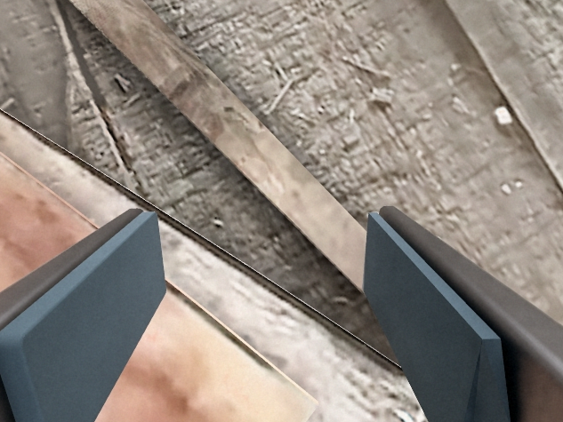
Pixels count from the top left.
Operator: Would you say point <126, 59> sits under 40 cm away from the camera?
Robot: yep
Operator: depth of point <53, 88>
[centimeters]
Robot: roughly 16.6 cm
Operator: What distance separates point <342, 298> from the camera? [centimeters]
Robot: roughly 16.3 cm
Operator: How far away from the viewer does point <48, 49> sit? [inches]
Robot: roughly 6.6 in
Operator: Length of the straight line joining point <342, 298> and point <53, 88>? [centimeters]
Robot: roughly 18.6 cm
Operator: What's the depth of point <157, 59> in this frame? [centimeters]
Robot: roughly 16.2 cm
